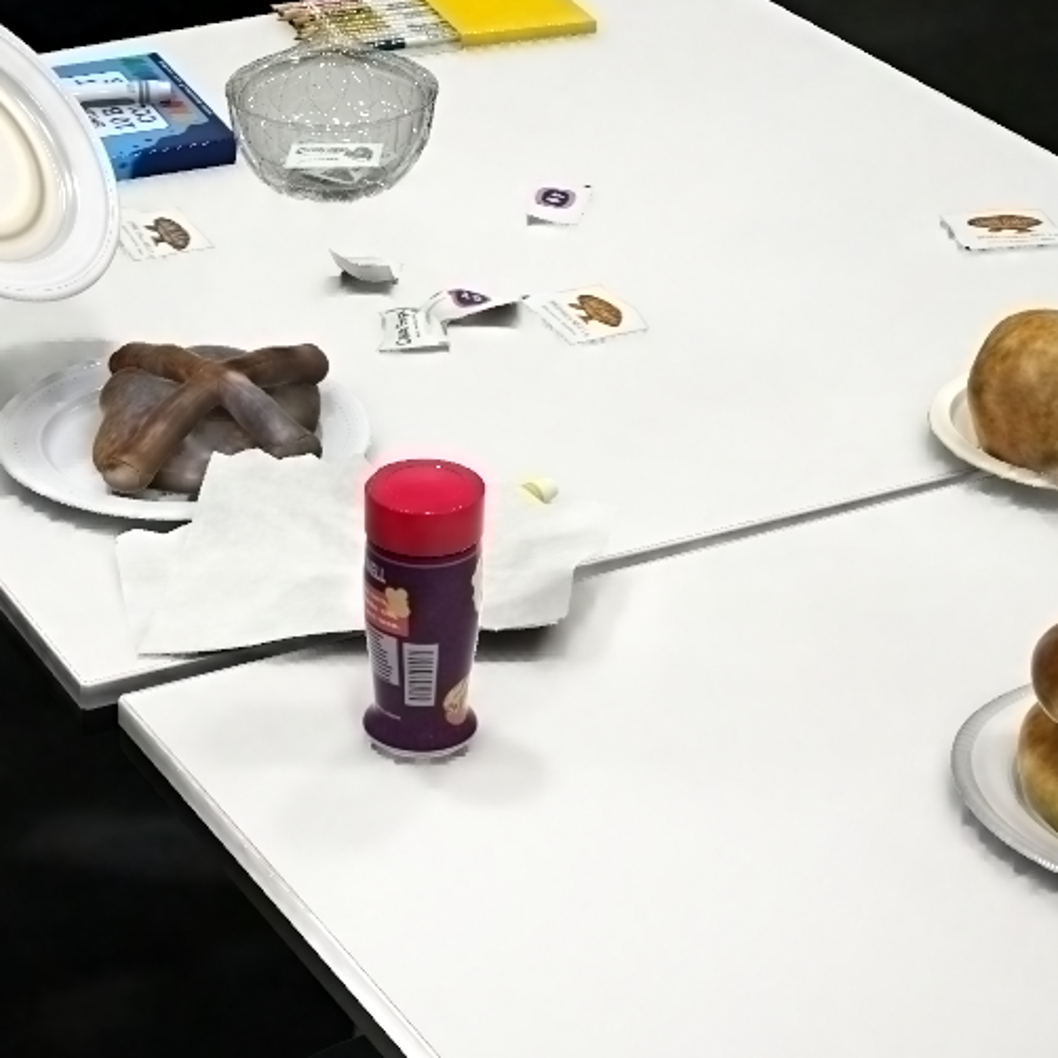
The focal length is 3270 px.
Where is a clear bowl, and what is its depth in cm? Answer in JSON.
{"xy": [323, 152], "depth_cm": 187.6}
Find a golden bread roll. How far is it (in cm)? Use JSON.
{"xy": [1031, 399], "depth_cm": 155.1}
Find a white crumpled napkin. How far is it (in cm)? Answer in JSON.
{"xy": [264, 557], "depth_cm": 151.3}
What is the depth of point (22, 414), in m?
1.664
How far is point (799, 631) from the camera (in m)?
1.468
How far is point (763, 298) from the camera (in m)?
1.778
